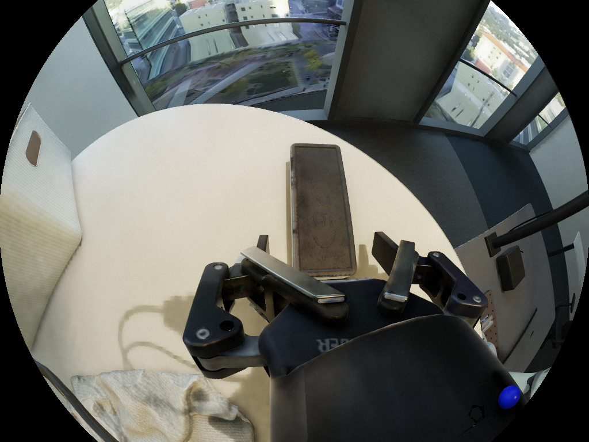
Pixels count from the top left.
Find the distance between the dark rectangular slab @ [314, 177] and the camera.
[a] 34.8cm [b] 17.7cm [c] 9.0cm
b
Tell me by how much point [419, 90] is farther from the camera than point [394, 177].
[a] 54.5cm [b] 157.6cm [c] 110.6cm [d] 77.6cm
c
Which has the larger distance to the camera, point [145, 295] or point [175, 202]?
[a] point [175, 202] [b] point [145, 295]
a
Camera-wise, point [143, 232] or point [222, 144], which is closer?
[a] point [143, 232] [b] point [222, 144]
a
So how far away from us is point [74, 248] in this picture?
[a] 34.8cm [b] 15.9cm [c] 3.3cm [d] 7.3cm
b
